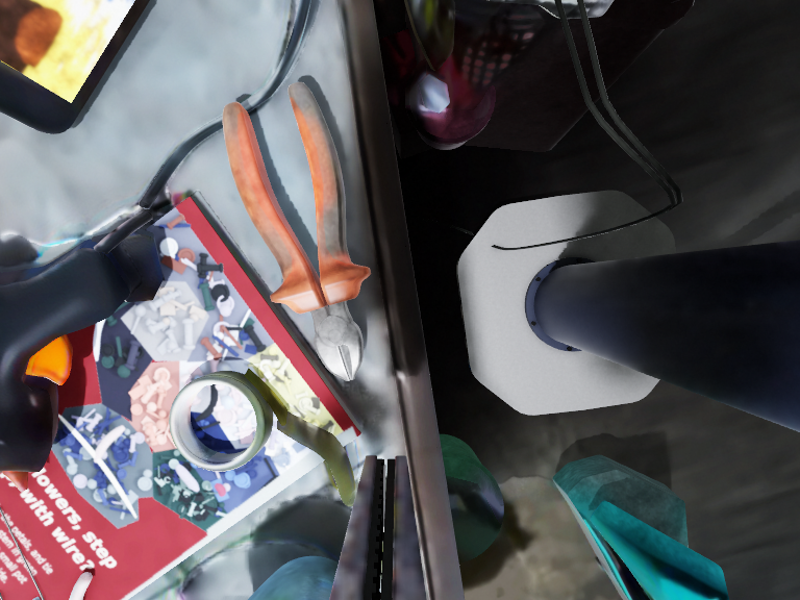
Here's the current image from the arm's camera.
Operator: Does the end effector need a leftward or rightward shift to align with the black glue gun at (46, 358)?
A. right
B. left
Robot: B
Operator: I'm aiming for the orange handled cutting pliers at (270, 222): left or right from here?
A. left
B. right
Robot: A
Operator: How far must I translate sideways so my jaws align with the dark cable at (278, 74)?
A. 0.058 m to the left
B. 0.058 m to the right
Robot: A
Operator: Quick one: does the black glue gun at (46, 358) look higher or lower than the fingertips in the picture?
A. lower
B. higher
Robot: B
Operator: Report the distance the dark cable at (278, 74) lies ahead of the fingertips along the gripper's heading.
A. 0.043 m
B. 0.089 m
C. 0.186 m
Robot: B
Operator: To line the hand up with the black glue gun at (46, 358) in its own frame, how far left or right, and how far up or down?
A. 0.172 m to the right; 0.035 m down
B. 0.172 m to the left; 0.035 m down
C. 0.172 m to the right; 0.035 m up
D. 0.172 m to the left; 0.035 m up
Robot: D
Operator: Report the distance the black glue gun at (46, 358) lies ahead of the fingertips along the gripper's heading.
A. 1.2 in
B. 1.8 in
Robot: B
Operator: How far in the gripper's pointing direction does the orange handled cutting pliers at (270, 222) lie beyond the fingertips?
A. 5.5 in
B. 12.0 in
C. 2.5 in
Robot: C
